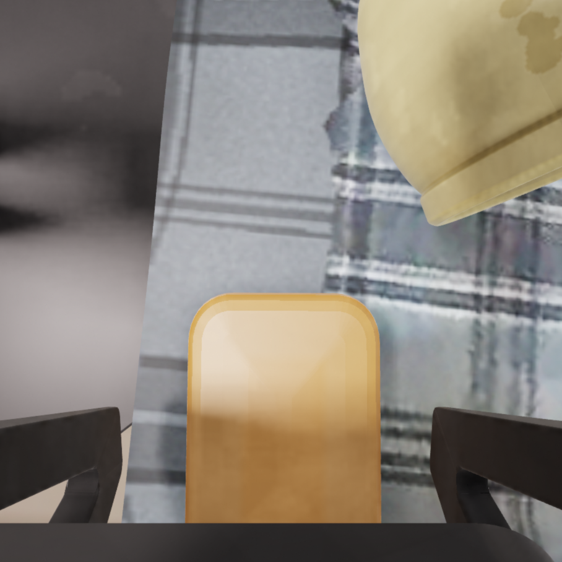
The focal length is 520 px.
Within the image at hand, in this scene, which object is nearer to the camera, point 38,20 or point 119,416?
point 119,416

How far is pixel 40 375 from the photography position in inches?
23.89

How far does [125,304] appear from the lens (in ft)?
2.023

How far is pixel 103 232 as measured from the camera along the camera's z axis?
2.038 feet

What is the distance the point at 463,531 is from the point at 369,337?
0.082 m

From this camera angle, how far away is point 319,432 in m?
0.108

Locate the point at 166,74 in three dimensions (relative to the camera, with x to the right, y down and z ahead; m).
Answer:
(-0.142, -0.256, 0.638)

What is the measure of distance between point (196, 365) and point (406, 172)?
0.059m

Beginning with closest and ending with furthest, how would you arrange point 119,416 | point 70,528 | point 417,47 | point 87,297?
point 70,528, point 417,47, point 119,416, point 87,297

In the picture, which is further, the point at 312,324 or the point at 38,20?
the point at 38,20

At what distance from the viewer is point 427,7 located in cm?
7.8

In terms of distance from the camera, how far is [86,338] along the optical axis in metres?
0.612

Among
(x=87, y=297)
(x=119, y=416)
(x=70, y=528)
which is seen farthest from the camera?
(x=87, y=297)

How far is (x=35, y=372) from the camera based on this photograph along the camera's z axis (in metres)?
0.607

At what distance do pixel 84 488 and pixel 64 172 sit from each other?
0.603m

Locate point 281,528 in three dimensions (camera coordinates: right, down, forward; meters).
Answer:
(0.000, 0.014, 0.029)

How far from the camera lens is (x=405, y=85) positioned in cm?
8.6

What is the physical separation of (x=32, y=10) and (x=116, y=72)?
131mm

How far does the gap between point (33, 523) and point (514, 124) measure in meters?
0.076

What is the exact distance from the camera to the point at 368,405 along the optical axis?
0.360 ft

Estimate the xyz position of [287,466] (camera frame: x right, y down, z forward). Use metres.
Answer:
(0.001, 0.038, 0.108)

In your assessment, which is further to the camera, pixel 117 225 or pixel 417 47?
pixel 117 225

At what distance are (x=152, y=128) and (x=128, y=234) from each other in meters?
0.134
